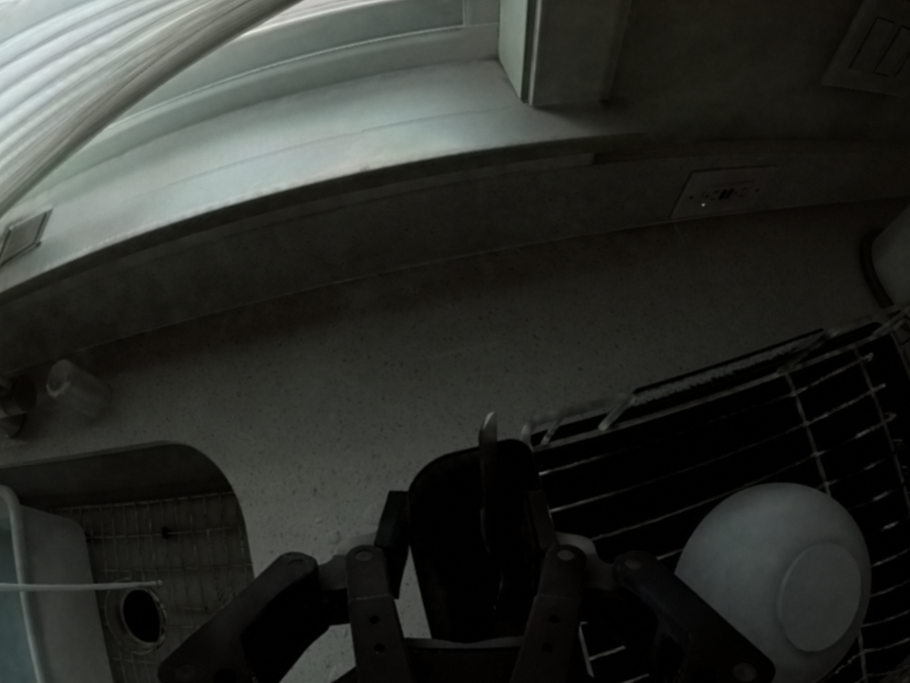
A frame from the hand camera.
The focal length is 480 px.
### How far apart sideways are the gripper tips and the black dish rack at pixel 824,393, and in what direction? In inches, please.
Roughly 12.9 in right.

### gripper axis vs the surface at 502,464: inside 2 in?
Yes

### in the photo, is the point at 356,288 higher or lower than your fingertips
In the photo, the point at 356,288 appears higher than the fingertips.

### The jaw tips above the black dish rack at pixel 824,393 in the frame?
No.

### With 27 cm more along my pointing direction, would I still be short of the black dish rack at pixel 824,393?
No

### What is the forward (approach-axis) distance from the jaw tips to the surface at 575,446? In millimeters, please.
That'd be 162 mm.

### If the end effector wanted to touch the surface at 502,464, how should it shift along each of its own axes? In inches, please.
Go 0.8 in right, 1.0 in down and 3.3 in forward.

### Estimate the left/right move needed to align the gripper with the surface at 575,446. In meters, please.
Looks like 0.079 m right.

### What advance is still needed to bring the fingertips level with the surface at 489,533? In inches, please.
1.8 in more.

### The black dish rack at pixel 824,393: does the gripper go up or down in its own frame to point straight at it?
Go down.

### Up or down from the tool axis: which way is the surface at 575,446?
Shift down.

